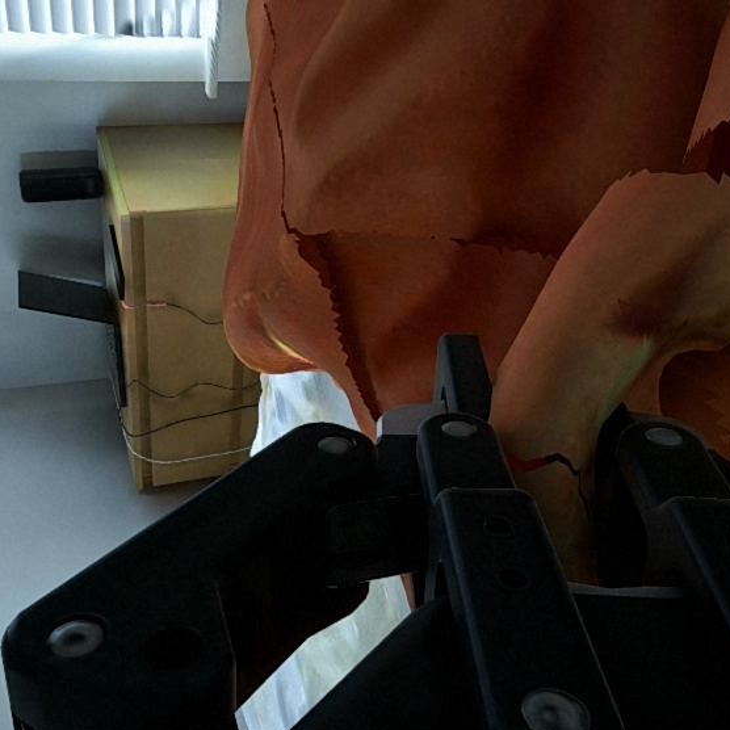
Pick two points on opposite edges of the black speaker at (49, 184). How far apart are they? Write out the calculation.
Physical span: about 18.8 cm
Endpoints: (19, 186), (102, 182)
Span in the image = sqrt((102 - 19)^2 + (186 - 182)^2) = 83 px
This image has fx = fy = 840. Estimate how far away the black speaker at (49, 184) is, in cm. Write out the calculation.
Distance = focal length * physical span / span in the image = 840 * 18.8 / 83 = 190.3 cm
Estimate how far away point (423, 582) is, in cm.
12.7
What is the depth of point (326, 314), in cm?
27.6
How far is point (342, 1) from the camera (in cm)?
29.7
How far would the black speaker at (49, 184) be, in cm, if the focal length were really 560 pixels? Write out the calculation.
Distance = focal length * physical span / span in the image = 560 * 18.8 / 83 = 126.8 cm
